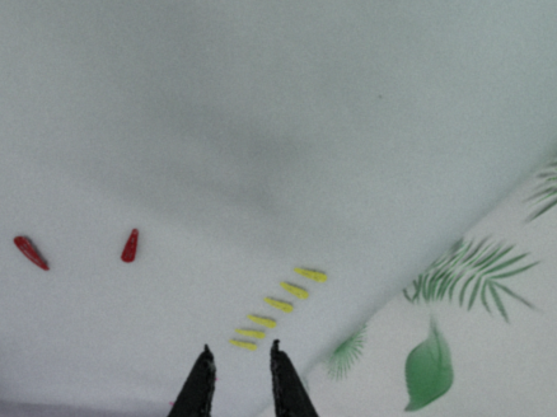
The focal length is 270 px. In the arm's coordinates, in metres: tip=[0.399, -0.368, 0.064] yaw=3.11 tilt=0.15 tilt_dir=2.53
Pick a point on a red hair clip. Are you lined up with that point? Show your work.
Red hair clip: at (18, 244)
Spot straight below the gripper: (221, 181)
Error right in the picture ≈ -0.189 m
Error up in the picture ≈ -0.051 m
Picture right, in the arm's axes = (cos(yaw), sin(yaw)) = (cos(3.11), sin(3.11)) = (-1.000, 0.032)
Picture up, in the arm's axes = (-sin(yaw), cos(yaw)) = (-0.032, -1.000)
Move = error right · picture right + error up · picture up = -0.189 · (-1.000, 0.032) + (-0.051) · (-0.032, -1.000) = (0.191, 0.045) m
New position = tip + move = (0.399, -0.368) + (0.191, 0.045) = (0.590, -0.323) m
Distance to move = √(0.191² + 0.045²) = 0.196 m
Lined up (within 0.02 m)? 0.196 ≥ 0.02, so no
